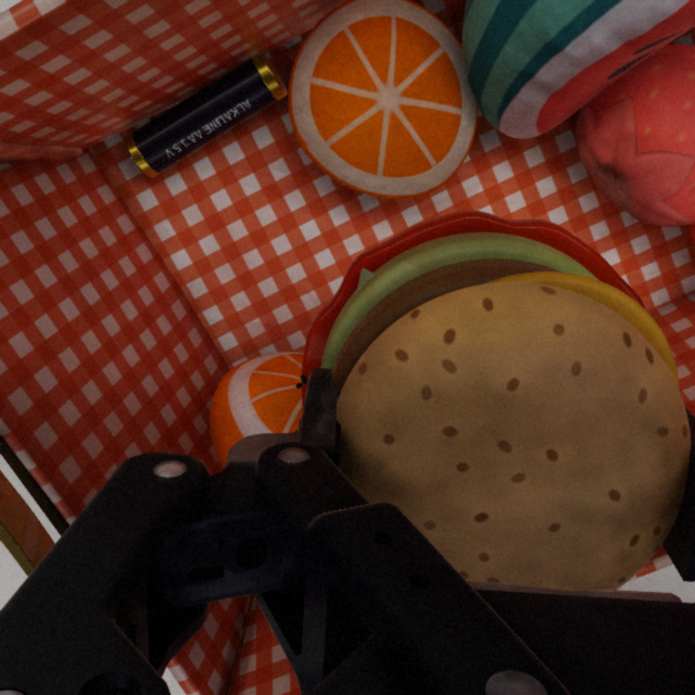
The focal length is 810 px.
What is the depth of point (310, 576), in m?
0.108
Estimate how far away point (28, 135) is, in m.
0.207
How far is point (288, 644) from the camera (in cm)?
12.0
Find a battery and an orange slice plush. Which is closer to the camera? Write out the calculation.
Battery: pixel (172, 125), depth: about 23.9 cm
Orange slice plush: pixel (402, 126), depth: about 21.3 cm
Comparison: 21.3 < 23.9
Answer: orange slice plush
